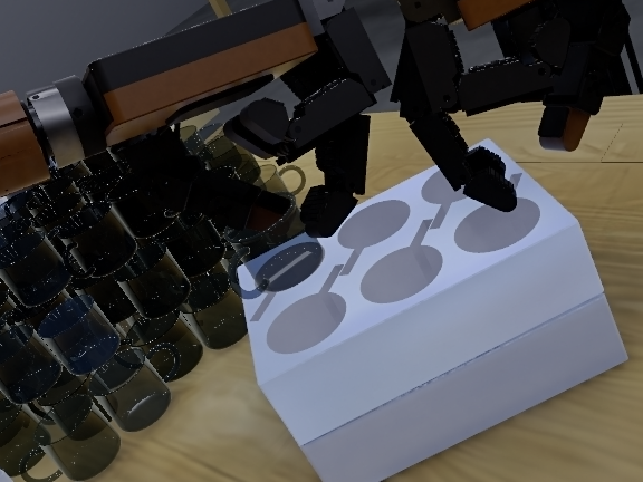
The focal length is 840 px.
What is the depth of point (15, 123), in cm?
43.7
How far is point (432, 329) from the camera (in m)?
0.505
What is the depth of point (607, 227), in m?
0.664
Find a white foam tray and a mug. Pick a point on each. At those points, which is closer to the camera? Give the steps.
White foam tray: pixel (581, 345), depth ~ 53.0 cm
Mug: pixel (37, 257), depth ~ 75.1 cm
Compare the depths: 53.0 < 75.1
Closer: white foam tray
